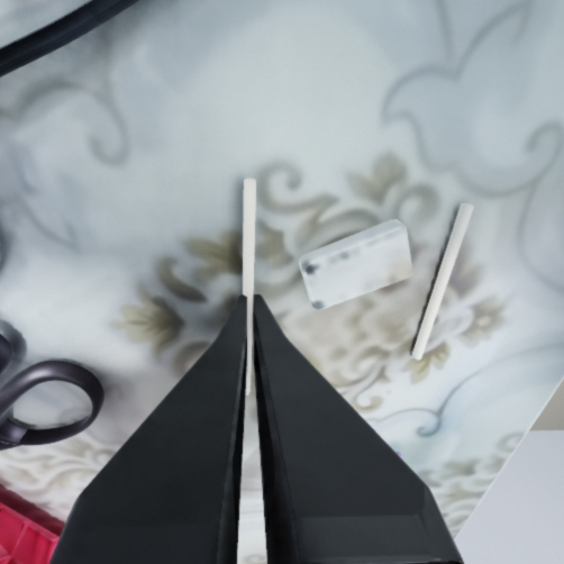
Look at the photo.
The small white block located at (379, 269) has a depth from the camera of 10.7 cm.
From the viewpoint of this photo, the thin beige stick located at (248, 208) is 8.3 cm away.
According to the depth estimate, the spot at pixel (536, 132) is 9.2 cm from the camera.
